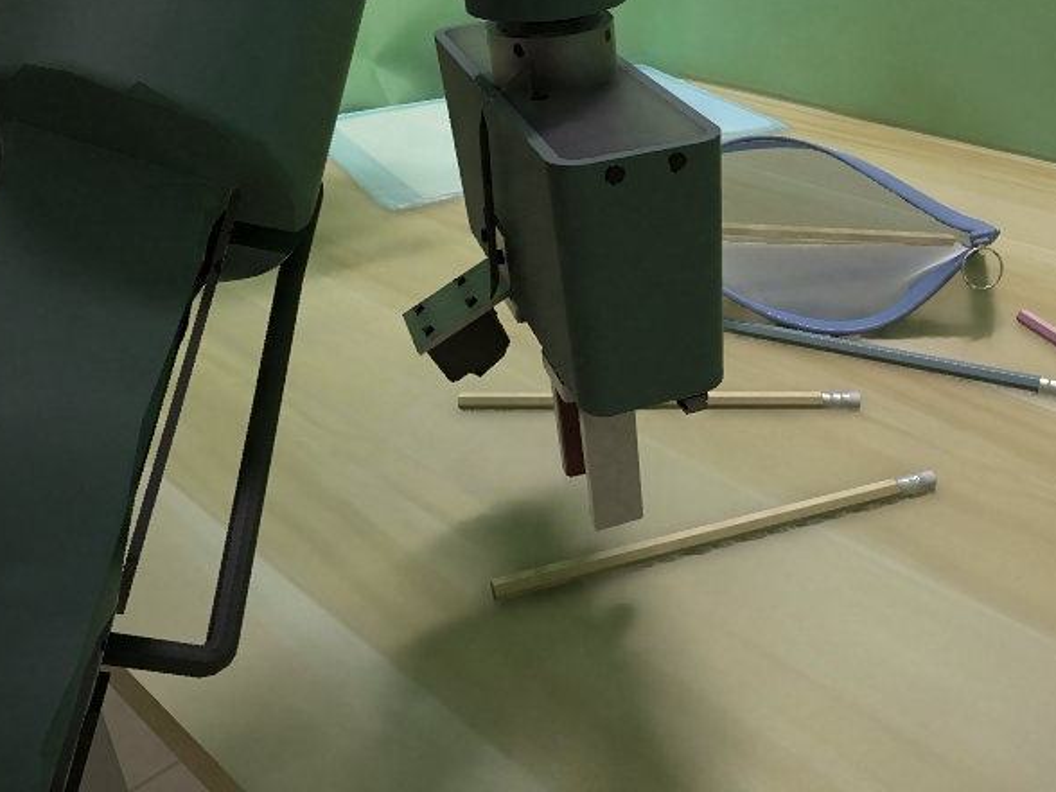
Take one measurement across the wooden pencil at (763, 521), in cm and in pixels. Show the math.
Actual span: about 18.7 cm
Edges: (492, 590), (935, 478)
Span in pixels = sqrt((935 - 492)^2 + (590 - 478)^2) = 457 px
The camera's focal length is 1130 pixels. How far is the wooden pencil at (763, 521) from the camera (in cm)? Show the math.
Depth = focal length * actual span / span in pixels = 1130 * 18.7 / 457 = 46.2 cm
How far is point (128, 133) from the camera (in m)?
0.17
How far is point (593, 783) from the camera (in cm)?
34.1
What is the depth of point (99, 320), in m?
0.16
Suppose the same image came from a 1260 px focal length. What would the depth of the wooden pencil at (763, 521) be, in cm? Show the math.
Depth = focal length * actual span / span in pixels = 1260 * 18.7 / 457 = 51.6 cm
